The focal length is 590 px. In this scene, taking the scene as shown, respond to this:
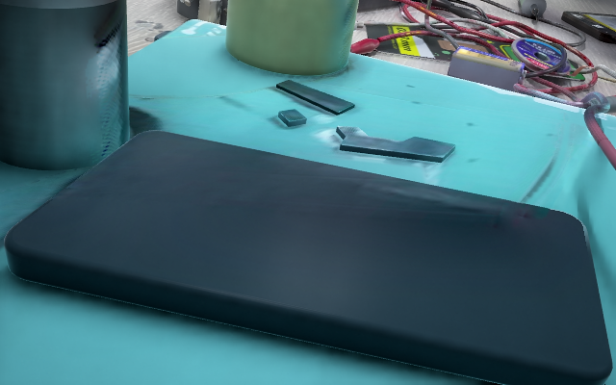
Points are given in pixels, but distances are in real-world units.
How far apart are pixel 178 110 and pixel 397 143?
8.9 cm

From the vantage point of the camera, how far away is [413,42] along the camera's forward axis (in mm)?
436

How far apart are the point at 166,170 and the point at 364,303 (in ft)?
0.248

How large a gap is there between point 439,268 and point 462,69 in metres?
0.251

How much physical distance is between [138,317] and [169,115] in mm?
110

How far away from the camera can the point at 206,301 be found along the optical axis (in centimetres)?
13.9

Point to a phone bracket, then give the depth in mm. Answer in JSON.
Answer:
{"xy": [356, 141], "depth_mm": 232}

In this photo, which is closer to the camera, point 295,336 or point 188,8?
point 295,336

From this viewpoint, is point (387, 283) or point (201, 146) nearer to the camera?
point (387, 283)

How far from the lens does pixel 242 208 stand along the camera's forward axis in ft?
0.551

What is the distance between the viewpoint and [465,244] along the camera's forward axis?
168mm

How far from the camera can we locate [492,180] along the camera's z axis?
8.90 inches

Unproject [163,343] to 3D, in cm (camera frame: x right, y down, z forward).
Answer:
(-3.3, 3.5, 13.6)

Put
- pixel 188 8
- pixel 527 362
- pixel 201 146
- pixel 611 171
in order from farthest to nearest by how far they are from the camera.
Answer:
pixel 188 8 > pixel 611 171 > pixel 201 146 > pixel 527 362

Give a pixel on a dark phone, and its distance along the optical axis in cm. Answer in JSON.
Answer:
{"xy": [341, 223], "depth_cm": 16.8}

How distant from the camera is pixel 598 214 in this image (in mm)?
216

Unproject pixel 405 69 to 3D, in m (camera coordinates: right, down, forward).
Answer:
(0.053, -0.066, 0.319)

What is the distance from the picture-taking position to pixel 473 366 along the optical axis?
0.136 meters

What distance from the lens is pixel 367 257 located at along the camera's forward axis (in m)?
0.157
